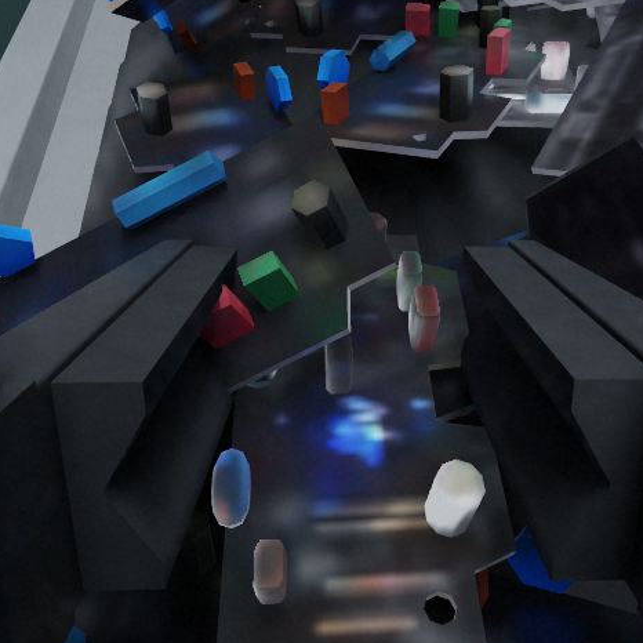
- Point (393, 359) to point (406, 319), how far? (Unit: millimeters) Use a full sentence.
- Point (406, 319) lies at a distance from point (393, 359) of about 9 mm.
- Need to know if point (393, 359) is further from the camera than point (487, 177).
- No
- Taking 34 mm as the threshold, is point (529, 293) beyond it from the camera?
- Yes
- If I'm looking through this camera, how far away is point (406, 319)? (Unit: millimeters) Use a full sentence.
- Measured from the camera, point (406, 319) is 116 mm away.
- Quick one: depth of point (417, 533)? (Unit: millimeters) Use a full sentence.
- From the viewpoint of this photo, point (417, 533) is 90 mm away.
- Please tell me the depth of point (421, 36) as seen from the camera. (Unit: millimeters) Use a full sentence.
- The z-distance from the camera to point (421, 36) is 192 mm.
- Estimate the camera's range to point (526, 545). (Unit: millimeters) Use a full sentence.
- From where the picture was taken, point (526, 545) is about 92 mm away.
